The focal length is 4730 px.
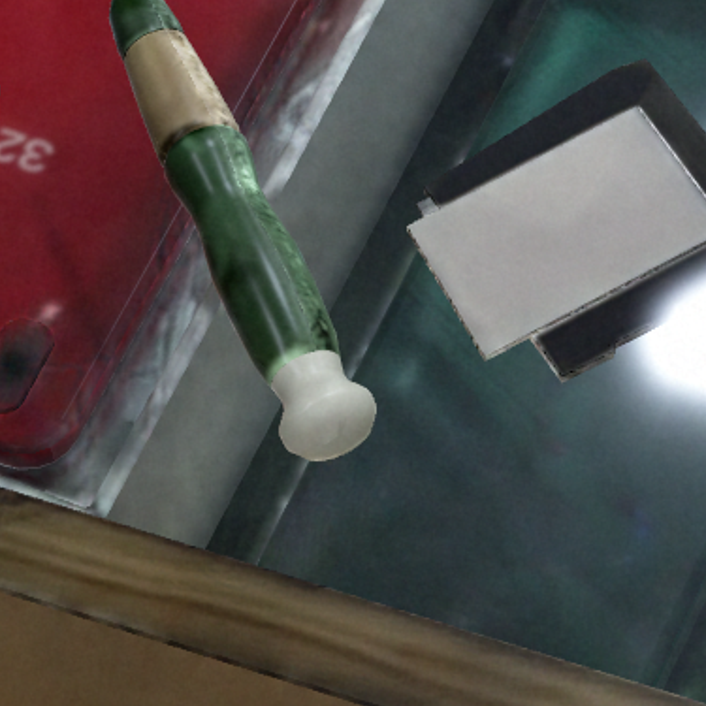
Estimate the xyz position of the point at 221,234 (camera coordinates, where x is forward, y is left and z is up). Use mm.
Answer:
(736, 21, 18)

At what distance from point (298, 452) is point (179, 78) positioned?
0.221 ft

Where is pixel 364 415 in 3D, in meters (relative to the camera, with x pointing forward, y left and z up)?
(0.721, -0.002, -0.009)

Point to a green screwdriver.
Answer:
(283, 285)

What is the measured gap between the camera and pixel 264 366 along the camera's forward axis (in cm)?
72.7

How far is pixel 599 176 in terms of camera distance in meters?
0.749

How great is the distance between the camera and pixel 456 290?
740 mm

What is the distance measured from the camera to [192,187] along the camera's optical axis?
0.742 m

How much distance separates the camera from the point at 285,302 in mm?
727

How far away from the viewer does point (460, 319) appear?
2.421 feet

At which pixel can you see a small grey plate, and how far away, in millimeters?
[539,241], 743 millimeters

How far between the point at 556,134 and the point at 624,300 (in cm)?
3.3

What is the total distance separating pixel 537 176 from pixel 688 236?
0.026 meters

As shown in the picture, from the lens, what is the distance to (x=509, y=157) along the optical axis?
29.63 inches

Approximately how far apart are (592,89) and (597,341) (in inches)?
1.84

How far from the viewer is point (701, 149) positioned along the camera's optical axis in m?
0.752
